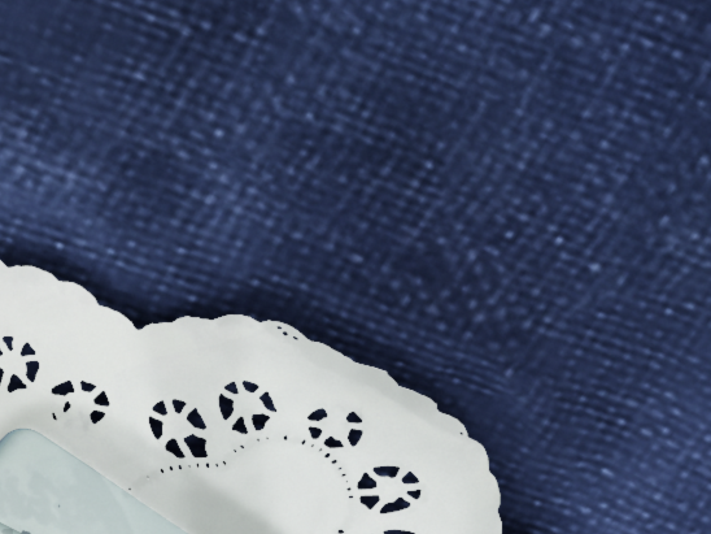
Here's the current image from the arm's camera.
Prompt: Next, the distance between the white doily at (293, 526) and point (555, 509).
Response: That's roughly 56 mm.

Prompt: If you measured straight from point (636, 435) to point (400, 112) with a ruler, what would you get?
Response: About 86 mm.

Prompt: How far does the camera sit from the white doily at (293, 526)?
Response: Somewhere near 293 mm.

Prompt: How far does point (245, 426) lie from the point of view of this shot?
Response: That's 283 mm.

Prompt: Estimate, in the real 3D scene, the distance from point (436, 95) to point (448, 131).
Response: They're about 8 mm apart.

